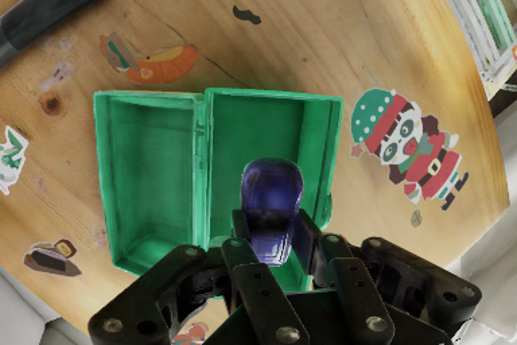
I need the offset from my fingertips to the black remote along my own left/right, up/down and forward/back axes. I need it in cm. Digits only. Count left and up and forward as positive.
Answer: (15.1, 13.7, 4.4)
